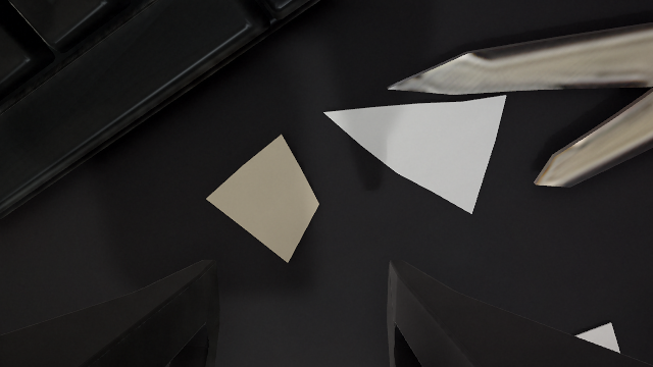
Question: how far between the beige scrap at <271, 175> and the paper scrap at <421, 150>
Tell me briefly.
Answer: Roughly 33 mm.

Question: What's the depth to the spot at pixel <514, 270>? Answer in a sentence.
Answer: It's 175 mm away.

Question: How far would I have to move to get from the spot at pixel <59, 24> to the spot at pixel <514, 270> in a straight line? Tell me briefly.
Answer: ~112 mm

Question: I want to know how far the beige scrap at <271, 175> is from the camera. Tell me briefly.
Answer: Looks like 162 mm.

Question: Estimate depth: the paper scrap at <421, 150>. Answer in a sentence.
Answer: I'd estimate 160 mm.

